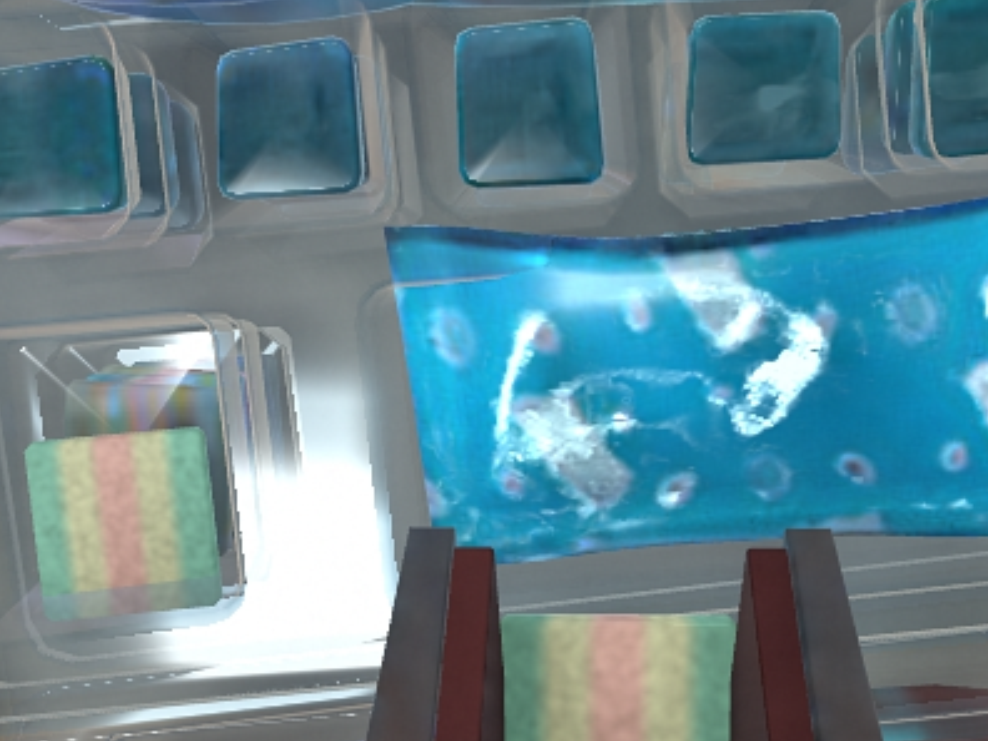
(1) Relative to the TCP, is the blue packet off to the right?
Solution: yes
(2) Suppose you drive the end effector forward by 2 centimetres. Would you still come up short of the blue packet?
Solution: yes
